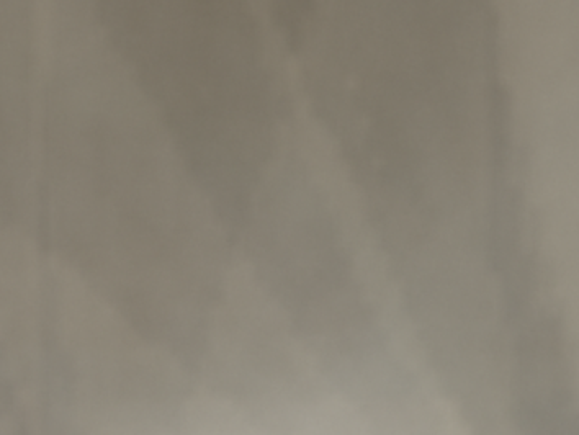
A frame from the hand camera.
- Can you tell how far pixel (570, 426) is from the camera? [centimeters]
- Around 11.0 centimeters.
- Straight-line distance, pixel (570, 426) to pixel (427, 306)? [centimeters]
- About 1.9 centimeters, straight-line.
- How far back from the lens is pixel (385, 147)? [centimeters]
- 9.8 centimeters, roughly.
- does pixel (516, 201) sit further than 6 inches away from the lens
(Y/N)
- N
